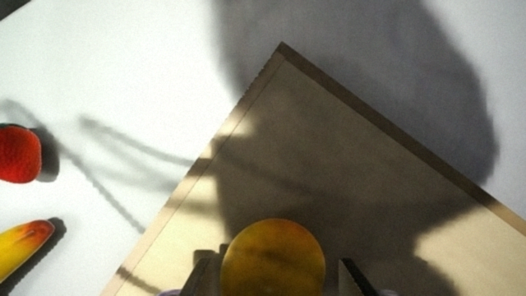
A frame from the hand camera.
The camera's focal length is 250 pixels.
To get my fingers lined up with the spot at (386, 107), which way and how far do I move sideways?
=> right 10.2 cm
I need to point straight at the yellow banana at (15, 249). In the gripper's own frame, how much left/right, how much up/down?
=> left 20.2 cm, then down 1.1 cm
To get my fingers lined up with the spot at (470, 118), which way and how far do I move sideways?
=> right 17.7 cm
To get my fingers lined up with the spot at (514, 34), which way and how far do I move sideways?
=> right 21.3 cm
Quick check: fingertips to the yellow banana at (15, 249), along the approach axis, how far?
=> 4.7 cm
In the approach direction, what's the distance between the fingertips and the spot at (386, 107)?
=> 7.4 cm
